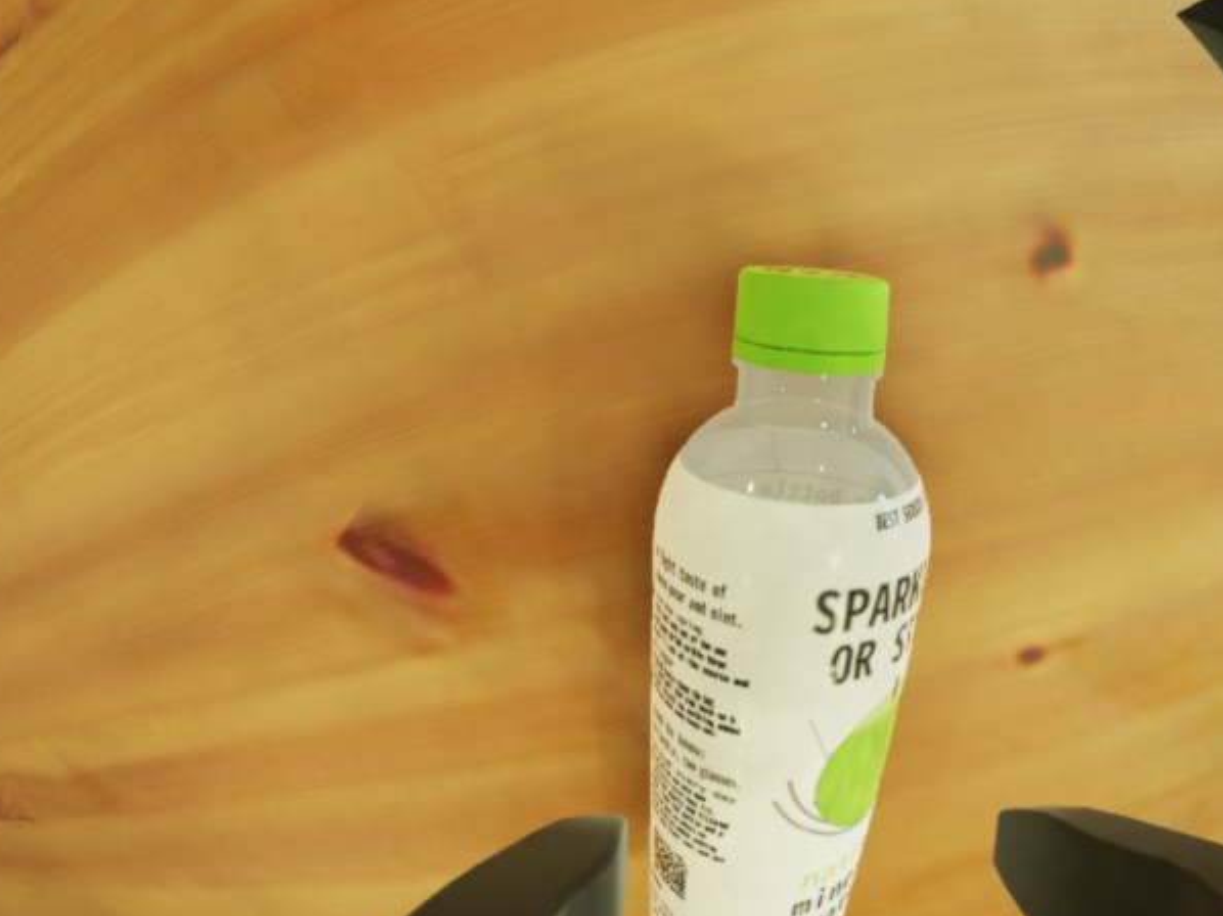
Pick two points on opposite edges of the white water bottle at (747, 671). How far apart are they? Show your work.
Physical span: about 5.5 cm
Endpoints: (652, 663), (901, 686)
Span in pixels = sqrt((901 - 652)^2 + (686 - 663)^2) = 250 px
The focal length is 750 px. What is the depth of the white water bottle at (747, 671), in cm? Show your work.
Depth = focal length * physical span / span in pixels = 750 * 5.5 / 250 = 16.5 cm
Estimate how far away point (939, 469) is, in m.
0.190
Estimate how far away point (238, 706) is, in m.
0.223
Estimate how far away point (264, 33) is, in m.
0.138
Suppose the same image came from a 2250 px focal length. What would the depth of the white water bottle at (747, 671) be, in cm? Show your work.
Depth = focal length * physical span / span in pixels = 2250 * 5.5 / 250 = 49.5 cm
